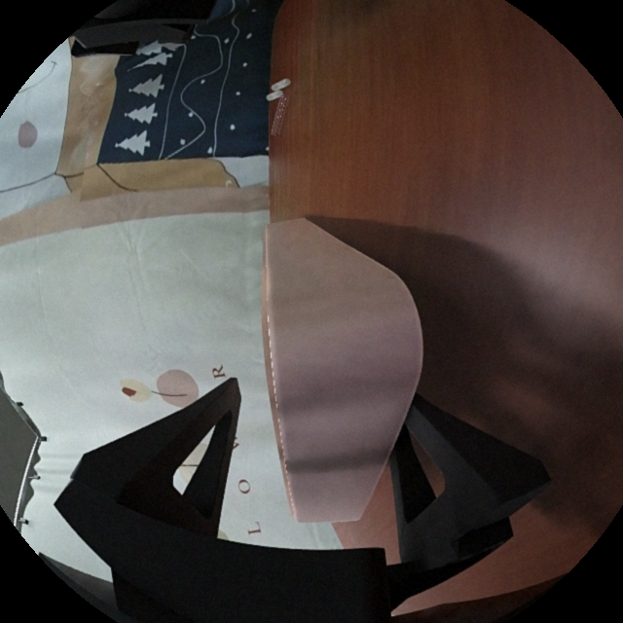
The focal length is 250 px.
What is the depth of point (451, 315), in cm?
11.0
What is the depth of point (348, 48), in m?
0.119
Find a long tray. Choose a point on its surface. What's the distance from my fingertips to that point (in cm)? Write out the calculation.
Where the fingertips would meet: at (310, 388), depth ~ 10.9 cm
Long tray: at (329, 324), depth ~ 6.8 cm
Forward = object depth - fingertip depth = 6.8 - 10.9 = -4.1 cm
Right of the fingertips ~ 0.5 cm
Down from the fingertips ~ -3.1 cm
Straight-line distance = sqrt(forward**2 + right**2 + down**2) = sqrt((-4.1)**2 + 0.5**2 + (-3.1)**2) = 5.2 cm
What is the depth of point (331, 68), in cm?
15.0
